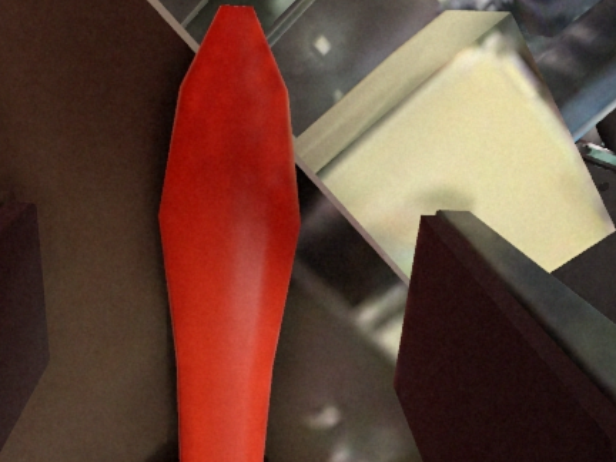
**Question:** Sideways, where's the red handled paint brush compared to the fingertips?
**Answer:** right by 0.1 centimetres

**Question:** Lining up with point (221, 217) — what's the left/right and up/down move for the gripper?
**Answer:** left by 0.0 centimetres; up by 0.8 centimetres

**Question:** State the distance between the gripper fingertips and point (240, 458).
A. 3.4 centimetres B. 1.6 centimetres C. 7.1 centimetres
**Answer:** A

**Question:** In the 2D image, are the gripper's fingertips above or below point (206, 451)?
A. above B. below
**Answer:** A

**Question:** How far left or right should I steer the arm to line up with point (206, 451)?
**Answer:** left by 0.3 centimetres

